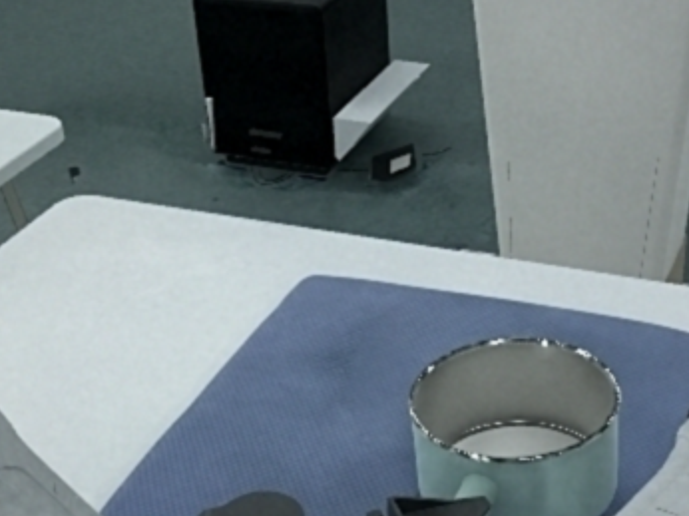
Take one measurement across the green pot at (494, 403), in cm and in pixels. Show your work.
Physical size ≈ 17.4 cm
Opposite edges: (418, 476), (618, 404)
Size in pixels = √((618 - 418)² + (476 - 404)²) = 213 px
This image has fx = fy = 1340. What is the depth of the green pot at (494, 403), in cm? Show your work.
Distance from the camera = focal length × physical size / size in pixels = 1340 × 17.4 / 213 = 109.5 cm
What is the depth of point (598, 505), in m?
1.07
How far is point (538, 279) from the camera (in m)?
1.44
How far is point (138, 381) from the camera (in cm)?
130.1
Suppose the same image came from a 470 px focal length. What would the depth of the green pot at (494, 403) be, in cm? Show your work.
Distance from the camera = focal length × physical size / size in pixels = 470 × 17.4 / 213 = 38.4 cm
